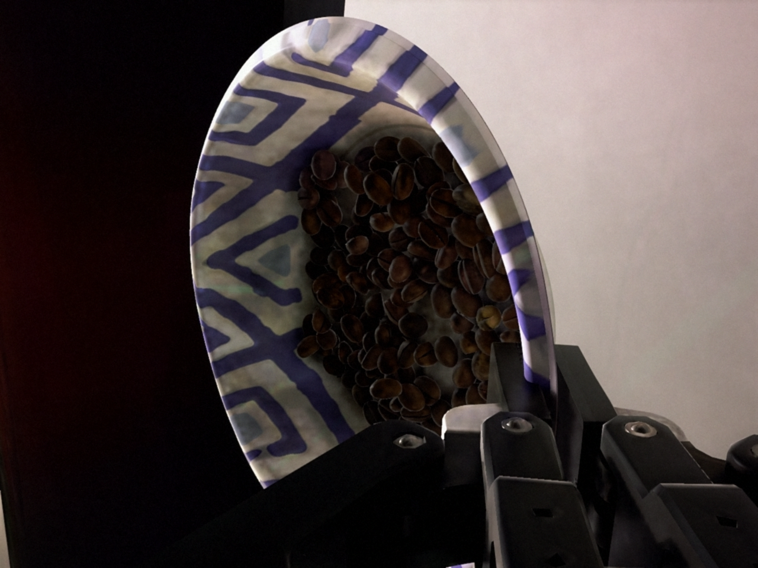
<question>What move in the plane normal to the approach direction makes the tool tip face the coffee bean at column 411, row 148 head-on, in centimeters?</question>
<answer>2.7 centimetres to the left and 4.7 centimetres up</answer>
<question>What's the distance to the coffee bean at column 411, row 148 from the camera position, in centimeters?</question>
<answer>about 19.9 centimetres</answer>
